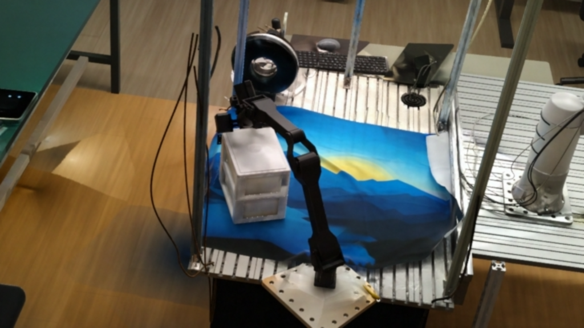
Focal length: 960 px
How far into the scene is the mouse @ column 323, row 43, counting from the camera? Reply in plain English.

That's 3.94 m.

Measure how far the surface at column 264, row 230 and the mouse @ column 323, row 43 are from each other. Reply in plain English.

Approximately 1.18 m.

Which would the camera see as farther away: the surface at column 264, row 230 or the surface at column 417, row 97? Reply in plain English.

Looks like the surface at column 417, row 97.

